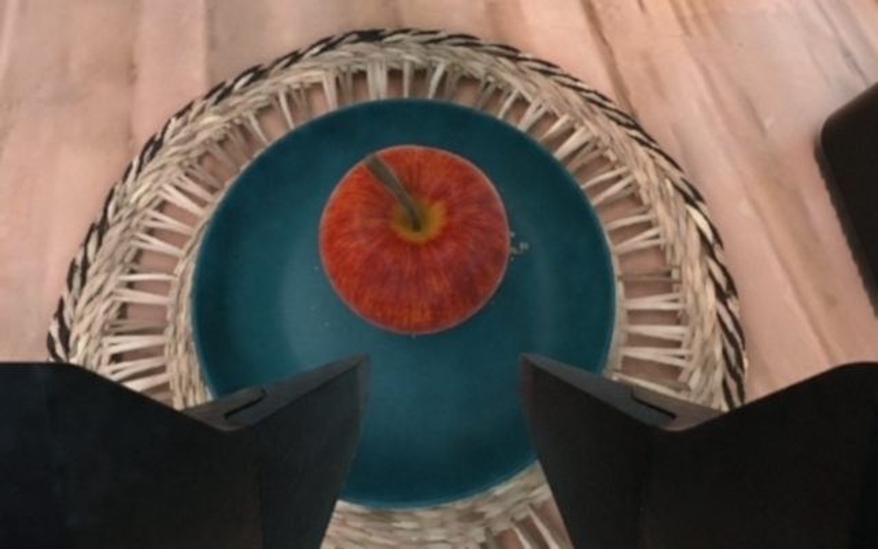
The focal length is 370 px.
Would a 4.8 centimetres advance of the TCP along its approach vector fall short of the round woven placemat at (x=698, y=309)? Answer yes or no. yes
Gripper-frame vertical error to the red apple? (Unit: centimeters) up by 3.7
how far till the fingertips are even with the red apple
(Unit: centimeters) Digits only. 4.6
Sideways and up-down adjustment to point the claw at the point at (x=432, y=423)? (Unit: centimeters) left by 0.4 and down by 5.9
alignment move for the point at (x=408, y=461)? (Unit: centimeters) left by 1.6 and down by 7.0
Is the fingertip distance to the point at (x=181, y=272) shorter than 40 centimetres? Answer yes or no. yes
I want to know how far the point at (x=408, y=461) is from the camera. (Unit: centimeters) Digits only. 17.1
Can you confirm the round woven placemat at (x=698, y=309) lies to the right of the end effector? Answer yes or no. yes
